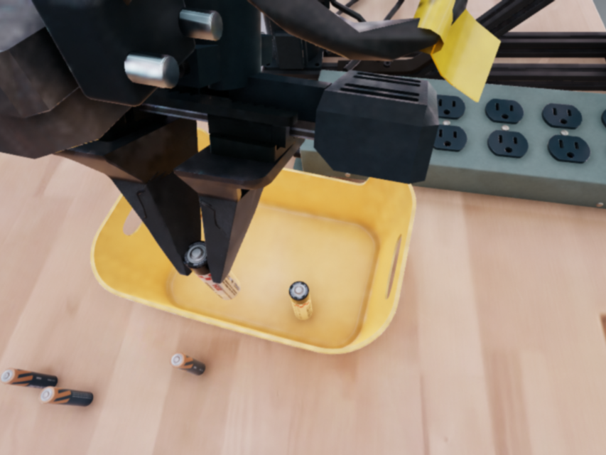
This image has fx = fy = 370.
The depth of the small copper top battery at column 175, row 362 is 25.2 centimetres.
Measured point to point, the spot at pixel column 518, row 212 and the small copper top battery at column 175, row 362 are 30.8 centimetres apart.
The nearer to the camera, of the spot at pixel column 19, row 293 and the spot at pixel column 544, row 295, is the spot at pixel column 544, row 295.
